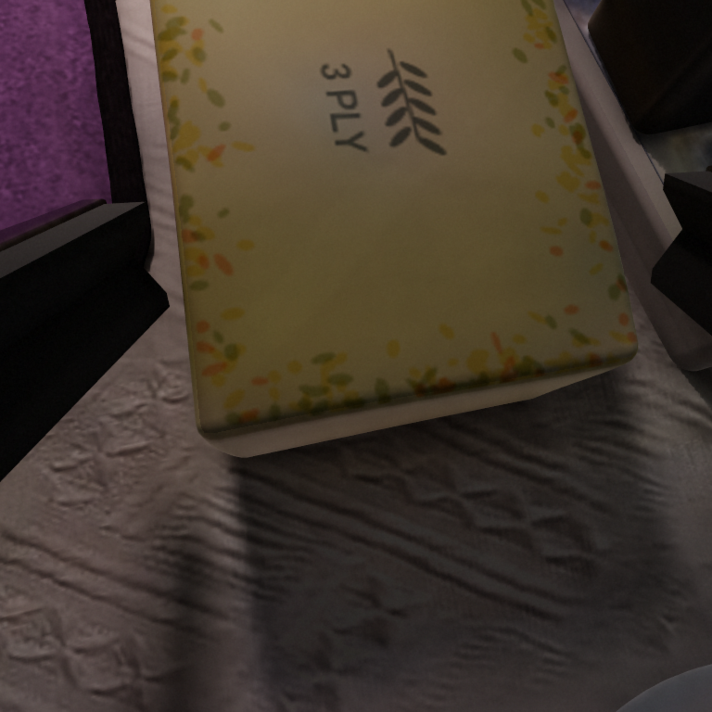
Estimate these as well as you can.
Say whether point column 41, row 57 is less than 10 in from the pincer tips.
Yes.

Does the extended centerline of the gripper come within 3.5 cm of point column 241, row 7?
No.

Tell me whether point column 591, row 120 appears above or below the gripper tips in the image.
Above.

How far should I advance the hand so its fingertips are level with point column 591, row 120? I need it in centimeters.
4.8 cm.

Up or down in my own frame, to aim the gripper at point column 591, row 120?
Up.

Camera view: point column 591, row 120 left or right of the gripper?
Right.

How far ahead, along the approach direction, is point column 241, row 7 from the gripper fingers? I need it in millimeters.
11 mm.

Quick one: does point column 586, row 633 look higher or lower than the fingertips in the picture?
Lower.

